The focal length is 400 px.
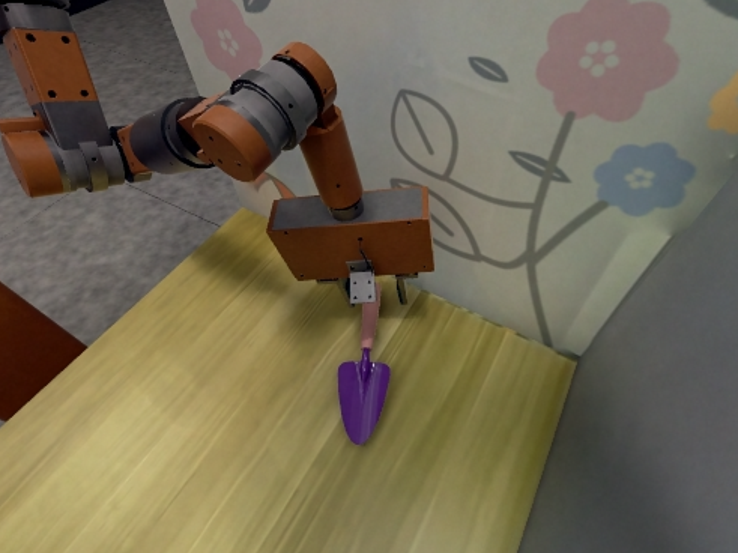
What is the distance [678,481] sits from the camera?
18.1cm

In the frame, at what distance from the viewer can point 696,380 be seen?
0.671 ft

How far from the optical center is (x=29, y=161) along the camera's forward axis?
0.42m

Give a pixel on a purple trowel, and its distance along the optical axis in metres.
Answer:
(359, 401), 0.500 metres

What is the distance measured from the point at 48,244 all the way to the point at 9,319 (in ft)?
4.50

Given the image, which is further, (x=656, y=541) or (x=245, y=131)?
(x=245, y=131)

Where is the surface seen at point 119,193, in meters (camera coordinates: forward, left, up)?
(1.882, 1.063, 0.360)

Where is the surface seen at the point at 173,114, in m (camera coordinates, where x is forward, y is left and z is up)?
(0.335, 0.149, 0.126)

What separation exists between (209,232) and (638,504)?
1.73 metres

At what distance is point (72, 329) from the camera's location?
4.835ft

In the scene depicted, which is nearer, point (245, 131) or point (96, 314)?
point (245, 131)

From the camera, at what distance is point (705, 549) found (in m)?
0.14

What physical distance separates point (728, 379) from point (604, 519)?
124mm

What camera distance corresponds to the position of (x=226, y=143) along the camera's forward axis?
24.9 cm

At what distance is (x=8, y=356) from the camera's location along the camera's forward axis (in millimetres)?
606

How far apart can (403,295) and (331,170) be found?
0.706ft

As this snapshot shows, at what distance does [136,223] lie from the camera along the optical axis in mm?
1768
